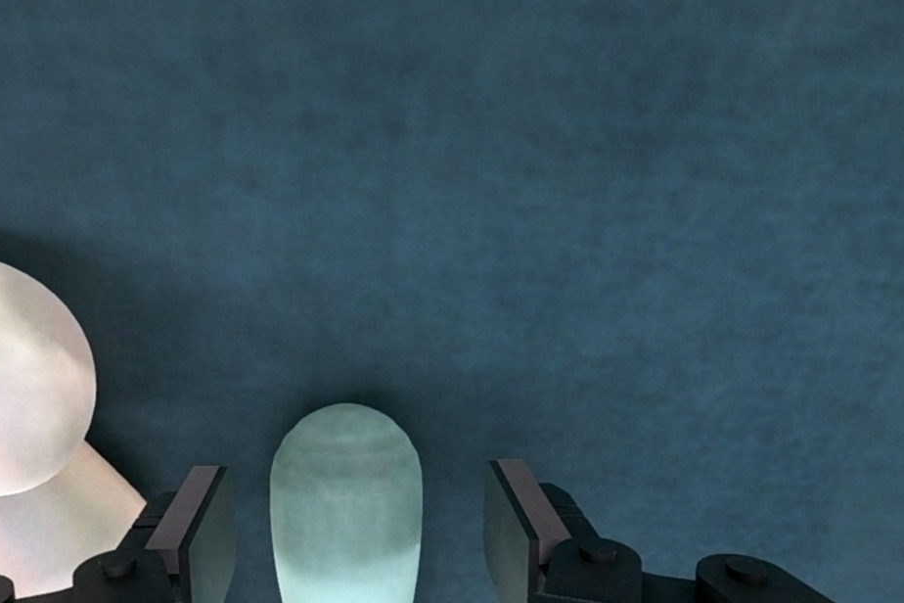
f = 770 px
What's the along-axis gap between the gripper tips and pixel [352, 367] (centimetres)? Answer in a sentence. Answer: Counting only the direction the gripper points, pixel [352, 367] is ahead of the jaw tips by 2.4 centimetres.
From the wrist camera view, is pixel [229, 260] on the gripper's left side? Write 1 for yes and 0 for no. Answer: 1
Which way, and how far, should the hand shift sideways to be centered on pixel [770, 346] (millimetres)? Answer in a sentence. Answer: Measured sideways from the fingers, the position of pixel [770, 346] is 91 millimetres to the right.
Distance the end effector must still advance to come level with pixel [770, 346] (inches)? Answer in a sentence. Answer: Along the gripper's pointing direction, pixel [770, 346] lies ahead of the fingertips by 0.9 inches.
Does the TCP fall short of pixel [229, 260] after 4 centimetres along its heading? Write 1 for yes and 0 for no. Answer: 0
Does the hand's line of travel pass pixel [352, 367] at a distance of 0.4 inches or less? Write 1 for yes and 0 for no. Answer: 0
